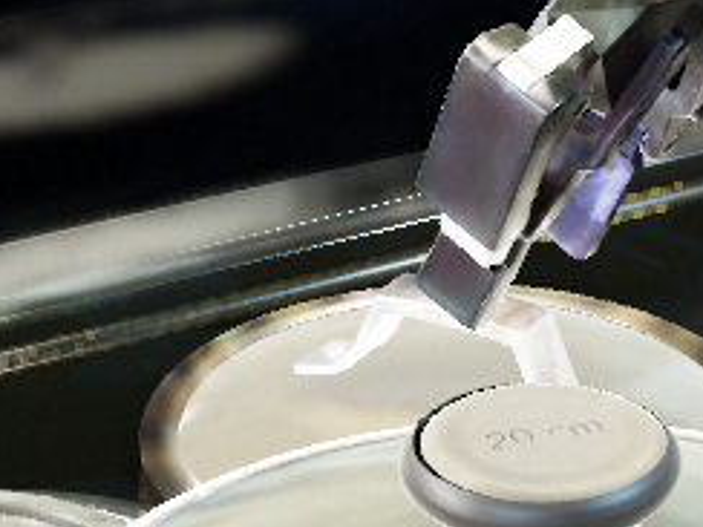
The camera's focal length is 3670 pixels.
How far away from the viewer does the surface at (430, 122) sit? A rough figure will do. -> 1.15 metres.
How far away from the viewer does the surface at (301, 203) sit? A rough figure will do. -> 1.13 metres.
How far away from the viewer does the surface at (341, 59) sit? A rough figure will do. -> 1.12 metres.
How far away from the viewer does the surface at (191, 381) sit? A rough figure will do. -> 1.04 metres.
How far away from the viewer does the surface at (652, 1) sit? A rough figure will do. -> 0.88 metres.
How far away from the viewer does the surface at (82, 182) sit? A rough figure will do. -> 1.10 metres.
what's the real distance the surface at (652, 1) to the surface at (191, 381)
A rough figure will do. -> 0.22 metres.
